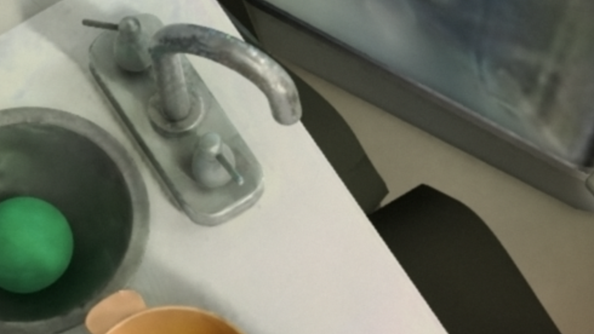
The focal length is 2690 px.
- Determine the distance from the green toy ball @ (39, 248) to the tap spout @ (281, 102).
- Just about 0.21 m.
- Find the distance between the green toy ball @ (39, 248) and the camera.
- It's about 1.76 m away.
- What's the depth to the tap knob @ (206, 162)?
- Approximately 1.72 m.
